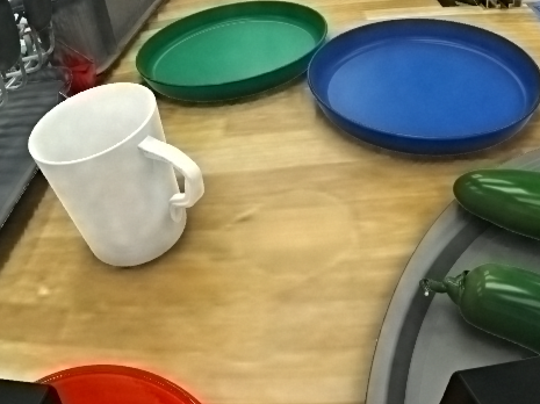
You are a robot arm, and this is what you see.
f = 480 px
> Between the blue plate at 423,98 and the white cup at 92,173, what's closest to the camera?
The white cup is nearer the lens.
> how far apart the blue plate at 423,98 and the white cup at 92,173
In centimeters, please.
Approximately 24.9 centimeters.
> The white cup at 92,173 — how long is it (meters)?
About 0.106 meters.
